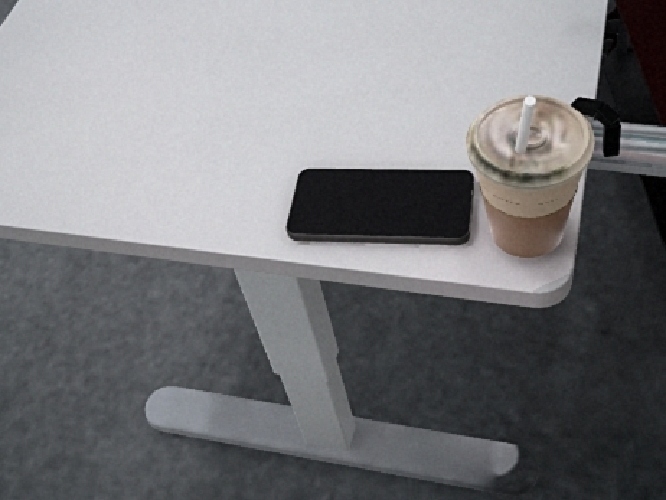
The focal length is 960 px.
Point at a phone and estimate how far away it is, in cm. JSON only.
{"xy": [401, 206], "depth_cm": 88.1}
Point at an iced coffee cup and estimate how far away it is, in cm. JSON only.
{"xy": [531, 219], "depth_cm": 77.8}
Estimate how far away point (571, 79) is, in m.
0.966
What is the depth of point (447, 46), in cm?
102.5
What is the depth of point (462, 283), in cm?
83.2
